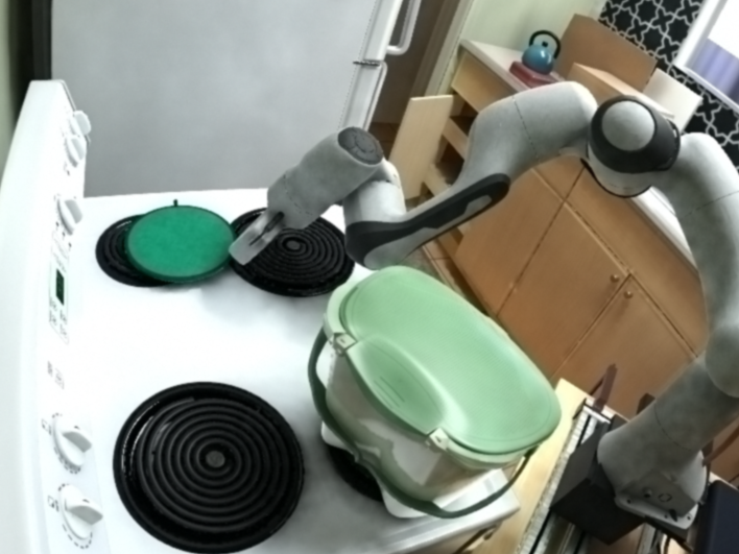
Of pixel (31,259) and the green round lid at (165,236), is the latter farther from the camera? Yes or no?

yes

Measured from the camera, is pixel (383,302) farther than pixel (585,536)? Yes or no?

no

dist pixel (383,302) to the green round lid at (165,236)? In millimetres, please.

474

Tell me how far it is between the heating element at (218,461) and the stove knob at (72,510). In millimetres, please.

279

